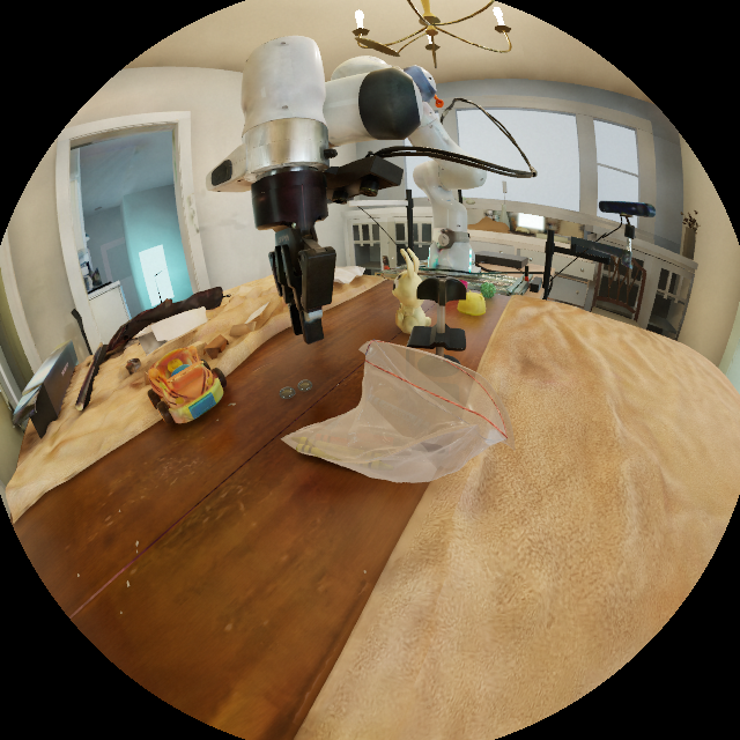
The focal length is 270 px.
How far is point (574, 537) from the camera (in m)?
0.120
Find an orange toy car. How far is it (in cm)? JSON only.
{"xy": [176, 378], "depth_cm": 23.3}
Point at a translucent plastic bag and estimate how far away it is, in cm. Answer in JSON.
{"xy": [404, 414], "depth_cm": 19.4}
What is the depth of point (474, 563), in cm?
11.9
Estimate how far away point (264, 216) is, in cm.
20.5
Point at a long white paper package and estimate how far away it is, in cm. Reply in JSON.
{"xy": [162, 335], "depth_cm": 35.8}
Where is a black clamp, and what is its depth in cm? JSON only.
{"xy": [442, 285], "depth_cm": 20.5}
